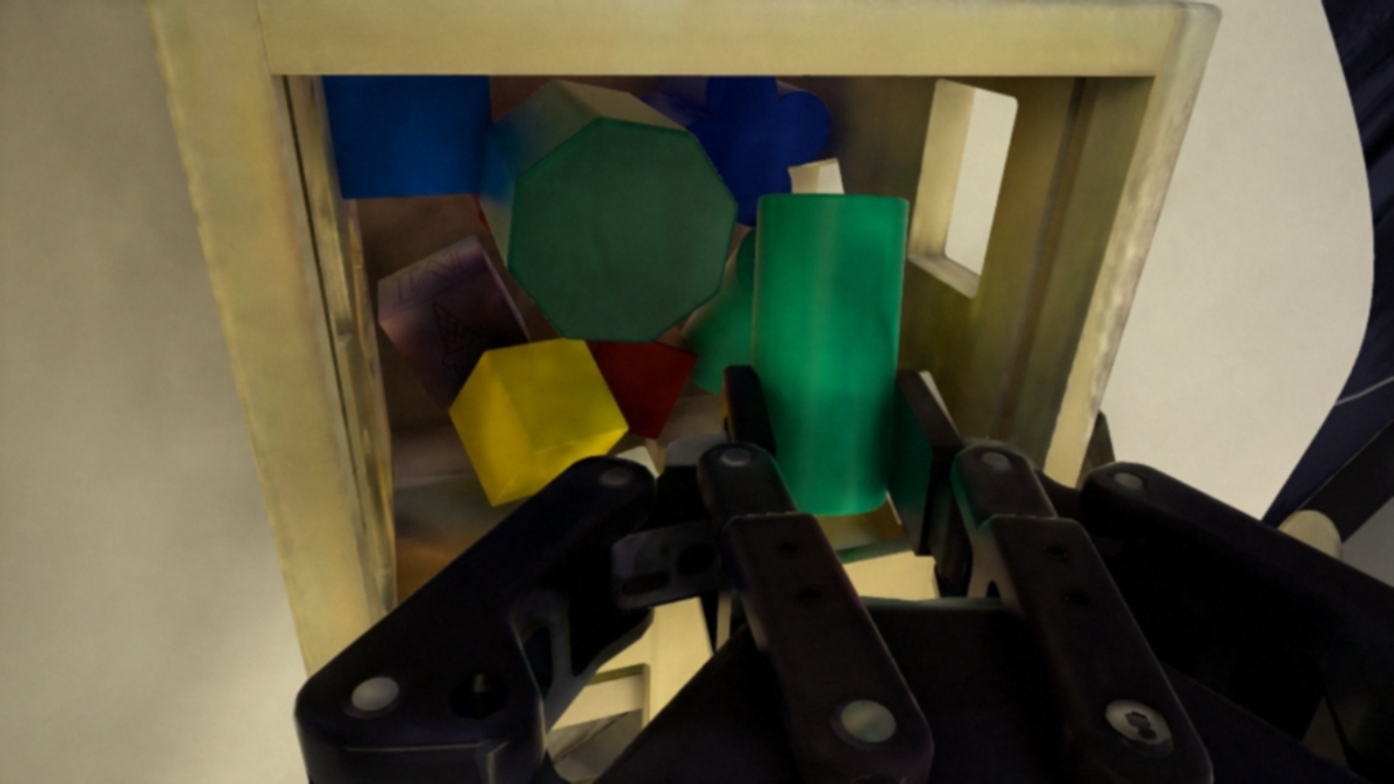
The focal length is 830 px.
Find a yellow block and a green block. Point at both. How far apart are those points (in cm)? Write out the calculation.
Yellow block: pixel (532, 425), depth ≈ 19.8 cm
Green block: pixel (829, 399), depth ≈ 15.4 cm
Gap across the image ≈ 6.4 cm
Depth gap = 19.8 - 15.4 = 4.4 cm
Total distance = sqrt(gap across the image^2 + depth gap^2) = sqrt(6.4^2 + 4.4^2) = 7.8 cm
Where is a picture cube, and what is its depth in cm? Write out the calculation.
Pixel: (440, 290)
Edge pixels: (398, 352), (506, 291)
Size in pixels = sqrt((506 - 398)^2 + (352 - 291)^2) = 124 px
Real size ≈ 3.1 cm
Depth = focal length * real size / size in pixels = 830 * 3.1 / 124 = 20.8 cm
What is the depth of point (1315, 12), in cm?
30.7
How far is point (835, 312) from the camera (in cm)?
15.2
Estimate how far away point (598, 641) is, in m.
0.12
